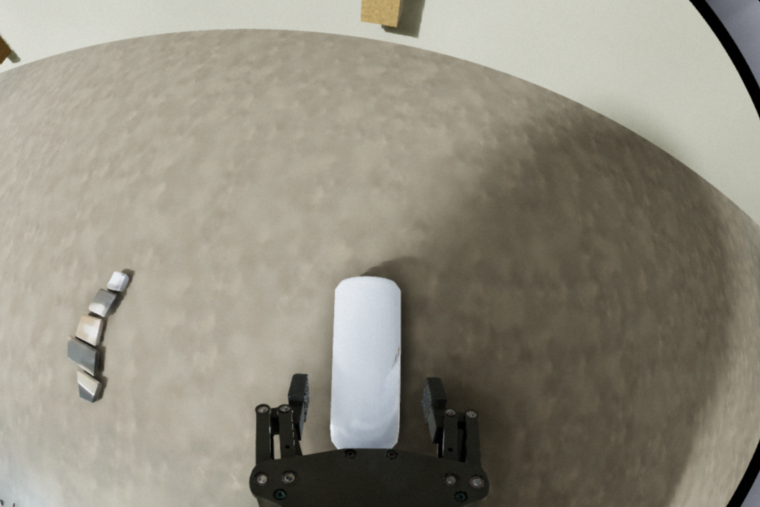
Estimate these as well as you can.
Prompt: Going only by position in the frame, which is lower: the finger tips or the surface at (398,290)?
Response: The finger tips are lower in the frame.

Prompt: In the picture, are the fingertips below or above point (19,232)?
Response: The fingertips appear below point (19,232) in the picture.

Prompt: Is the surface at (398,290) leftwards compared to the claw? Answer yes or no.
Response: No

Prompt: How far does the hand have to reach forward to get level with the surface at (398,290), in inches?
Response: 1.7 inches in the pointing direction.

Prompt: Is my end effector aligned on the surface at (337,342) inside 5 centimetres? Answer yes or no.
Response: Yes

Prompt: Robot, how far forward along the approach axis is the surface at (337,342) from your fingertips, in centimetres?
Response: Roughly 2.3 centimetres ahead of the tips.

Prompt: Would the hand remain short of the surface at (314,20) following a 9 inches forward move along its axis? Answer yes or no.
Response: Yes

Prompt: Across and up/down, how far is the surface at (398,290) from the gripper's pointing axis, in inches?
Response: Aligning the claw with the surface at (398,290) in the gripper's own frame takes 0.7 inches to the right and 1.6 inches up.

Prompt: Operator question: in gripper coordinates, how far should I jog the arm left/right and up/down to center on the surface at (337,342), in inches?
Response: In gripper coordinates, pointing the fingers straight at the surface at (337,342) calls for a shift of 0.6 inches to the left and 0.7 inches up.

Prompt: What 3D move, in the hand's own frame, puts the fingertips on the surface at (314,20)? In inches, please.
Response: Go 2.4 inches to the left, 11.4 inches up and 12.6 inches forward.

